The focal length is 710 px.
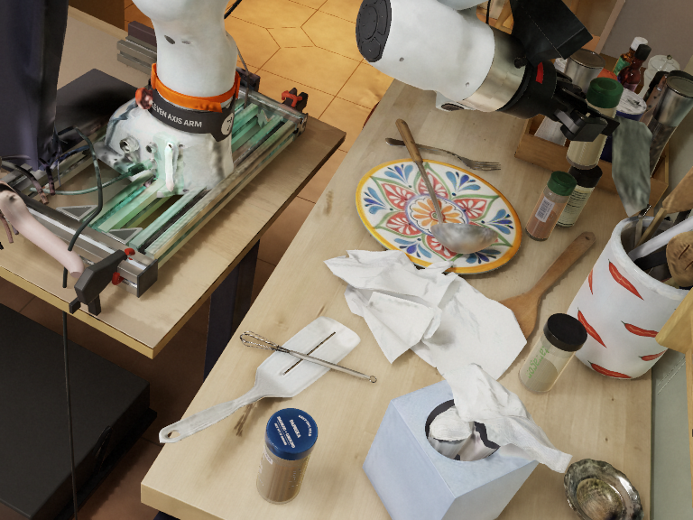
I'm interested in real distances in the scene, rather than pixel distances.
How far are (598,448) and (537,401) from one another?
0.090 meters

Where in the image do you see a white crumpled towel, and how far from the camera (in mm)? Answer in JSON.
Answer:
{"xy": [390, 278], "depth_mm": 953}

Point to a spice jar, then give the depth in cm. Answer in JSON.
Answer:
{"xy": [540, 367], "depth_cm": 87.3}

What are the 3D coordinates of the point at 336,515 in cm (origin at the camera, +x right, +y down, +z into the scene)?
(-1.1, 26.6, 73.7)

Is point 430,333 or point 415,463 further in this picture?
point 430,333

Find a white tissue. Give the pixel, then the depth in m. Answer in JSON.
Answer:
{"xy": [500, 423], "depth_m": 0.661}

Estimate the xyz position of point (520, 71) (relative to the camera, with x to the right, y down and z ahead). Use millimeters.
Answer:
(186, -202, 760)

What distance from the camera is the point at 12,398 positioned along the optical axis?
1564mm

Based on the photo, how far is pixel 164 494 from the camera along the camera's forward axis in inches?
28.32

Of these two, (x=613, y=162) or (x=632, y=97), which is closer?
(x=613, y=162)

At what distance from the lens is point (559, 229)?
116.3cm

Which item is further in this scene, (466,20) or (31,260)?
(31,260)

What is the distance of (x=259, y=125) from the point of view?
1298mm

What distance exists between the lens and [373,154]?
121.3 centimetres

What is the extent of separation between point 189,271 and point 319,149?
40.0cm

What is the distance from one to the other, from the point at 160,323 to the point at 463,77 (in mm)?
503

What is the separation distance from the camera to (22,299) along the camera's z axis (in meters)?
1.999

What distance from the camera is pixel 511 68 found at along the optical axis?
2.471ft

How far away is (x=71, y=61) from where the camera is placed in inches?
52.17

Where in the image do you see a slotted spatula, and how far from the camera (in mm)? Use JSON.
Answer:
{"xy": [300, 379], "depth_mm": 847}

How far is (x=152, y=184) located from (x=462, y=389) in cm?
58.9
